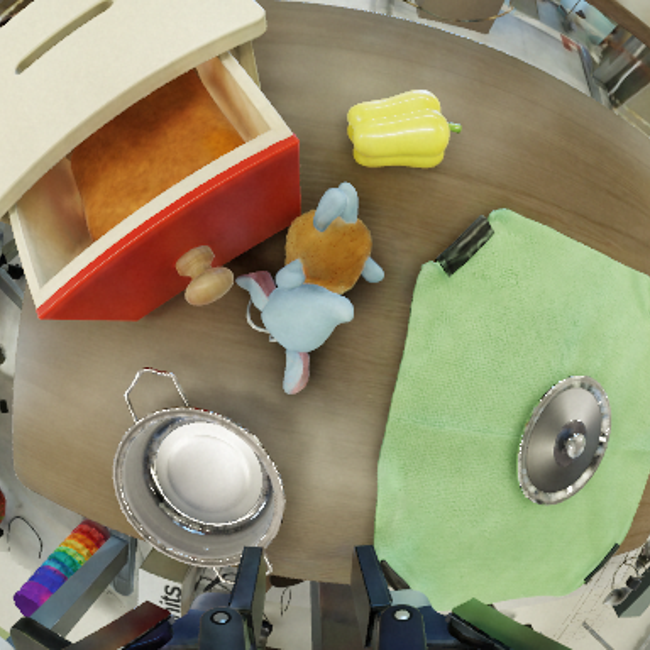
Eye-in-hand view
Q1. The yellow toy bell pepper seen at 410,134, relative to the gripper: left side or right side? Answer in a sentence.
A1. Measured against the claw, the yellow toy bell pepper seen at 410,134 lies right.

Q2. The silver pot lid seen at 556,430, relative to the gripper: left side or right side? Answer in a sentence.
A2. Measured against the claw, the silver pot lid seen at 556,430 lies right.

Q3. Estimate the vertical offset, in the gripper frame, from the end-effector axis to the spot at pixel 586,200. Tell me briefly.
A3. It's 0.198 m up in the gripper's frame.

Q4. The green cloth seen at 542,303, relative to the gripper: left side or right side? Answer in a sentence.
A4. Measured against the claw, the green cloth seen at 542,303 lies right.

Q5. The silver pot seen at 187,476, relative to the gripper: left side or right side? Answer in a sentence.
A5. Measured against the claw, the silver pot seen at 187,476 lies left.

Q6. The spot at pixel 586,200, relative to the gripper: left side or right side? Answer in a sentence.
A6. Measured against the claw, the spot at pixel 586,200 lies right.

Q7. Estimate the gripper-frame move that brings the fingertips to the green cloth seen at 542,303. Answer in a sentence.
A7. It's 0.160 m to the right, 0.111 m up and 0.080 m forward.

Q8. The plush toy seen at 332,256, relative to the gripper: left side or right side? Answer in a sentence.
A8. Measured against the claw, the plush toy seen at 332,256 lies right.

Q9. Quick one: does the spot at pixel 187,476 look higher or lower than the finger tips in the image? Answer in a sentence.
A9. The spot at pixel 187,476 is higher in the image.

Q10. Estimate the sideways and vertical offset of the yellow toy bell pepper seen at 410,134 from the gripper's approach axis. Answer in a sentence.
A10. It's 0.056 m to the right and 0.199 m up in the gripper's frame.

